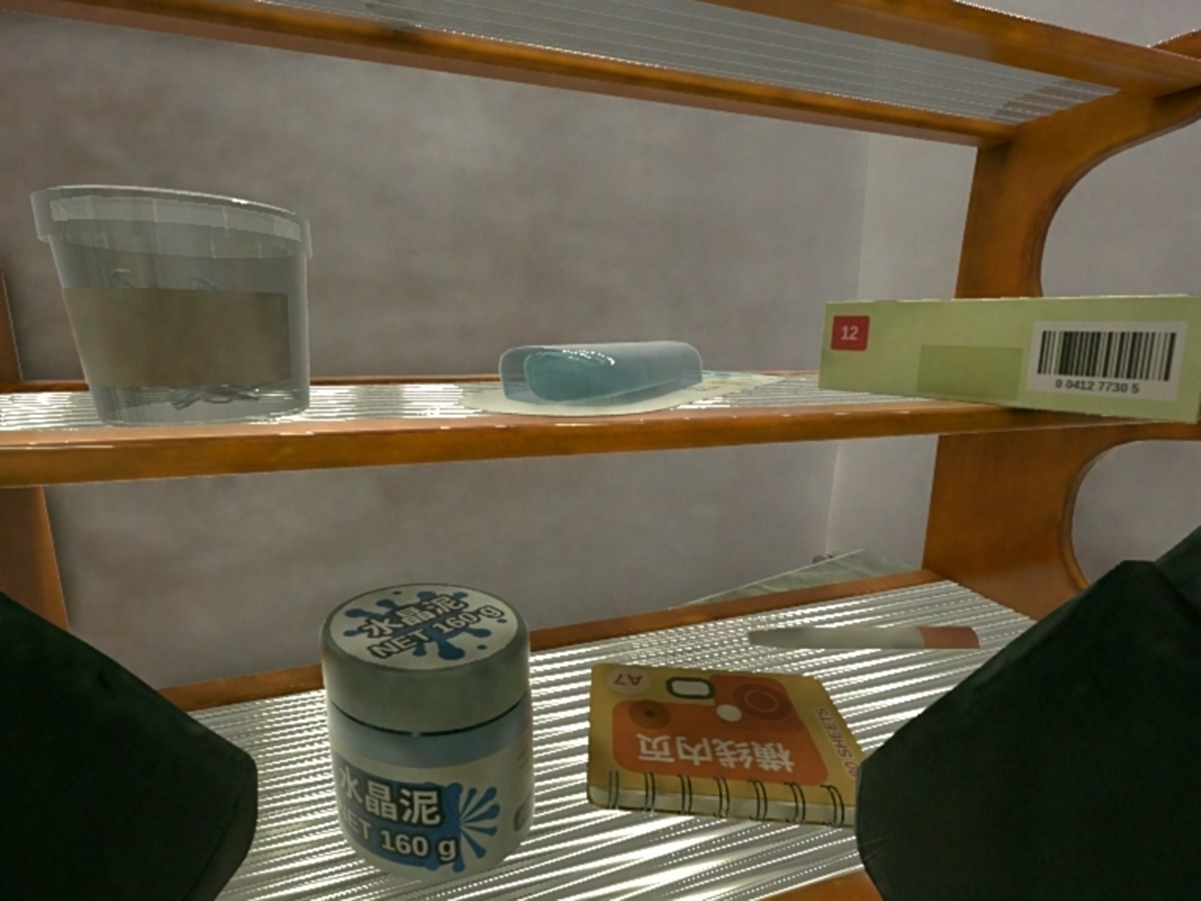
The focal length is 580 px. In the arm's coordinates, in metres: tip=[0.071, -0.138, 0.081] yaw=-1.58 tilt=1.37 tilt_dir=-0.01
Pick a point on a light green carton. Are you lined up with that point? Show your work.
Light green carton: at (987, 343)
Spot straight below the gripper: below the image
Offset right in the image ≈ 0.132 m
Offset up in the image ≈ 0.116 m
Image right, in the arm's axes = (cos(yaw), sin(yaw)) = (cos(-1.58), sin(-1.58)) = (-0.009, -1.000)
Image up, in the arm's axes = (-sin(yaw), cos(yaw)) = (1.000, -0.009)
Move = offset right * image right + offset up * image up = 0.132 * (-0.009, -1.000) + 0.116 * (1.000, -0.009) = (0.115, -0.133) m
New position = tip + move = (0.071, -0.138) + (0.115, -0.133) = (0.186, -0.271) m
Length of the move = sqrt(0.115^2 + (-0.133)^2) = 0.176 m
Lined up (within 0.02 m)? 0.176 >= 0.02, so no
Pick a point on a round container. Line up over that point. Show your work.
Round container: at (199, 329)
Spot straight below the gripper: below the image
Offset right in the image ≈ -0.088 m
Offset up in the image ≈ 0.061 m
Image right, in the arm's axes = (cos(yaw), sin(yaw)) = (cos(-1.58), sin(-1.58)) = (-0.009, -1.000)
Image up, in the arm's axes = (-sin(yaw), cos(yaw)) = (1.000, -0.009)
Move = offset right * image right + offset up * image up = -0.088 * (-0.009, -1.000) + 0.061 * (1.000, -0.009) = (0.062, 0.087) m
New position = tip + move = (0.071, -0.138) + (0.062, 0.087) = (0.133, -0.051) m
Length of the move = sqrt(0.062^2 + 0.087^2) = 0.107 m
Already lined up (within 0.02 m)? 0.107 >= 0.02, so no
